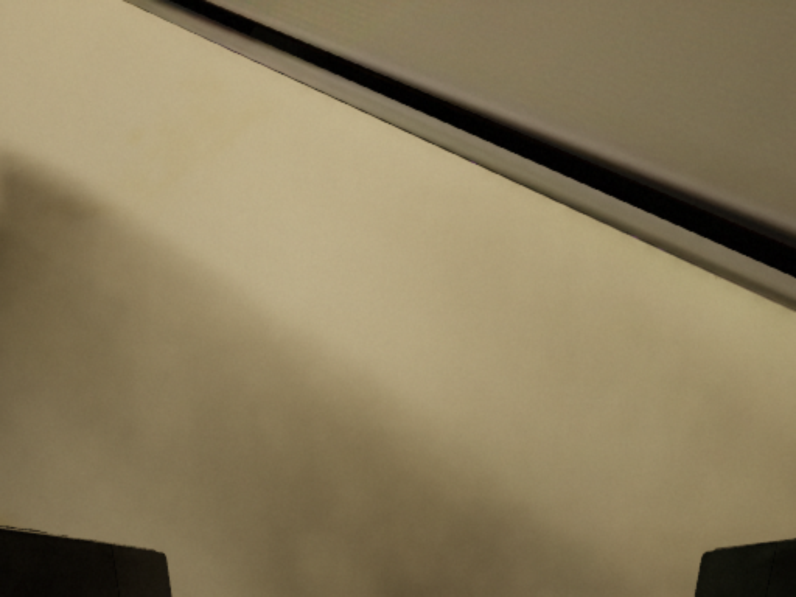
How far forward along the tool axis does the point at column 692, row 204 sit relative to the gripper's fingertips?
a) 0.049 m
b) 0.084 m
b)
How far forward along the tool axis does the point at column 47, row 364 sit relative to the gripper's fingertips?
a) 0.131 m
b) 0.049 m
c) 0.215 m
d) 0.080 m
a)
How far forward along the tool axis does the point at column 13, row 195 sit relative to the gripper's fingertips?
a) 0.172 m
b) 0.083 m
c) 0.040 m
a)
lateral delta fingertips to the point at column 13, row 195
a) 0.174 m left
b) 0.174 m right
a)
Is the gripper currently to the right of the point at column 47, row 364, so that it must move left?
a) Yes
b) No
a)
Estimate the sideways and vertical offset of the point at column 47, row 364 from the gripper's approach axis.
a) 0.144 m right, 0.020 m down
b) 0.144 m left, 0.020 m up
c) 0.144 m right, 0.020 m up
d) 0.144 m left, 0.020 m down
d)
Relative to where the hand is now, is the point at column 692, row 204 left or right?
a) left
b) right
b)
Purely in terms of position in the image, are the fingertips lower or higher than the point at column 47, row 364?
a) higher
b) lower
b)
